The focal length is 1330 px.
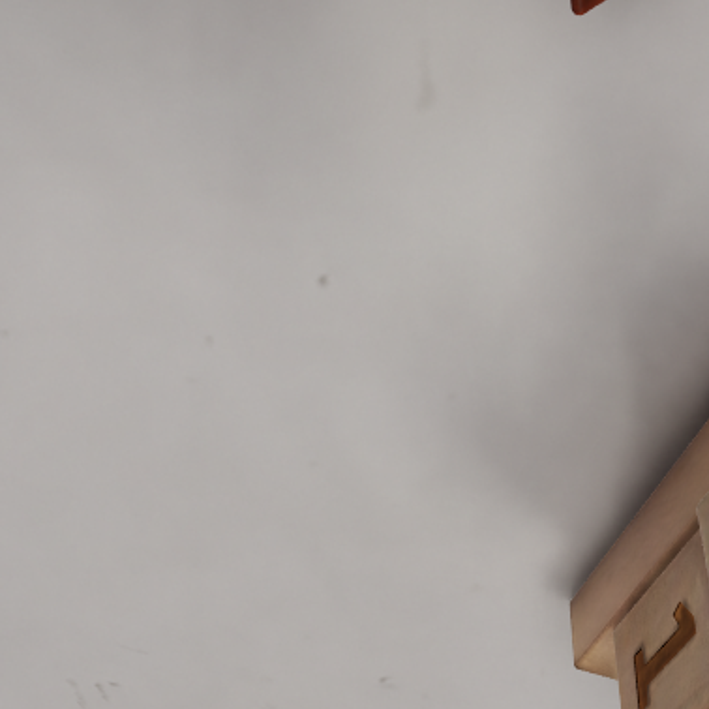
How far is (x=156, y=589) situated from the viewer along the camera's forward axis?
254 mm

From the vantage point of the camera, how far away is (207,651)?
0.872 ft

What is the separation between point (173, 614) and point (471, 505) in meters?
0.07

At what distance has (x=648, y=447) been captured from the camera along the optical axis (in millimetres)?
220

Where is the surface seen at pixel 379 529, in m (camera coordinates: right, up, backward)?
(0.004, -0.031, -0.238)

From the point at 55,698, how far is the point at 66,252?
121 millimetres

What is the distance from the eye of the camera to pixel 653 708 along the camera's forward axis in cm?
20.6

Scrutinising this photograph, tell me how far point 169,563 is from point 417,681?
0.188 ft

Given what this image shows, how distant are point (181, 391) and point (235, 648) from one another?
0.07 meters

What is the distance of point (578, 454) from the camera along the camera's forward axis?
0.729 ft

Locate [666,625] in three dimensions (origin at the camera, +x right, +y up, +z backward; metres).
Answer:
(0.049, -0.042, -0.209)

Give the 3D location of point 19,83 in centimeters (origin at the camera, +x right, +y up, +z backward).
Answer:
(-4.6, 3.7, -18.1)

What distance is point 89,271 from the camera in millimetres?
202

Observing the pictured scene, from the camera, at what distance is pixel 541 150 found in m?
0.18

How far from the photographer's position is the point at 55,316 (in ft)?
0.69

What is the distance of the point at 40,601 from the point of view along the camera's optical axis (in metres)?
0.26

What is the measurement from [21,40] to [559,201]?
7.8 centimetres
